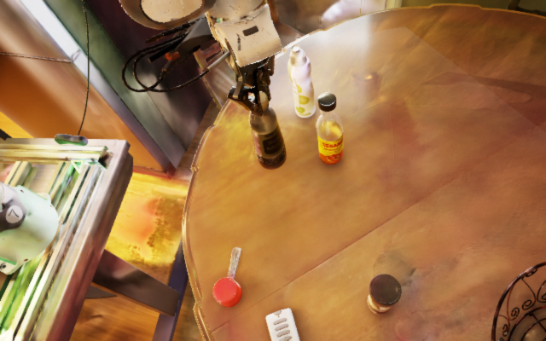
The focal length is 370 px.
From the camera's point of view, is the dark bottle @ <274, 150> more than 0.3 m away? (Y/N) -> Y
Work out how far the white remote @ <282, 320> is from the camera's viewpoint. (Unit: meters) -> About 0.68 m
What's the depth to the white spray bottle @ <297, 59>? (Unit: meters) -> About 0.78 m
Depth order question: does the wire basket @ <520, 276> come after the spot at pixel <484, 28> going away from the camera? (Y/N) -> N
What's the camera's distance to the spot at pixel <472, 16>? (Unit: meters) -> About 1.02 m
Between the red cup @ <228, 290> and the spot at pixel <168, 311>, which is nearer the lens? -> The red cup @ <228, 290>
